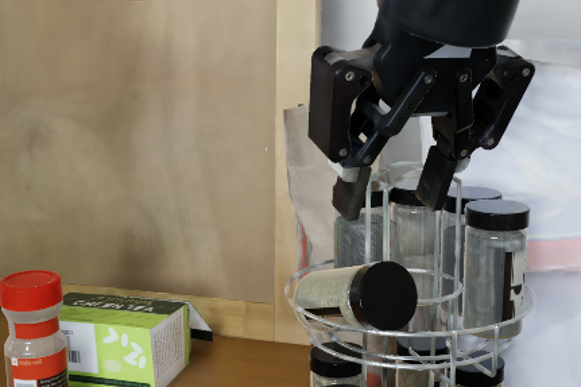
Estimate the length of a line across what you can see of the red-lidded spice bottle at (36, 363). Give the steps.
True size ≈ 5.3 cm
Edge pixels: (5, 366), (68, 361)
Size in the image = √((68 - 5)² + (366 - 361)²) = 63 px
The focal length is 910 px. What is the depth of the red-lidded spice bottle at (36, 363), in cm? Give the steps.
Depth = focal length · true size / size in the image = 910 · 5.3 / 63 = 76.6 cm
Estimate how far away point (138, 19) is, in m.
0.965
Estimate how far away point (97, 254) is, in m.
1.027
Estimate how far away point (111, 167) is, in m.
1.003
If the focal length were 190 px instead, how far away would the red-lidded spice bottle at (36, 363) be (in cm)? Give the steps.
Depth = focal length · true size / size in the image = 190 · 5.3 / 63 = 16.0 cm
